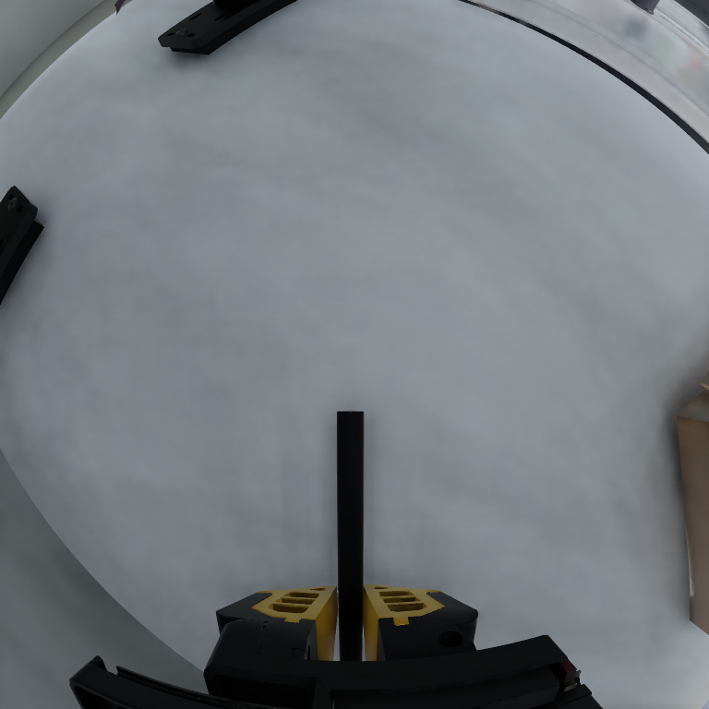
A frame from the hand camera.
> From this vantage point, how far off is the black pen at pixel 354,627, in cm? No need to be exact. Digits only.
11
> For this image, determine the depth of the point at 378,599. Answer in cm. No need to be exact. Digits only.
9
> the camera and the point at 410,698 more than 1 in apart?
yes
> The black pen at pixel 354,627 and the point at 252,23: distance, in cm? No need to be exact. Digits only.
46
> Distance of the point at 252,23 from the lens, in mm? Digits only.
224
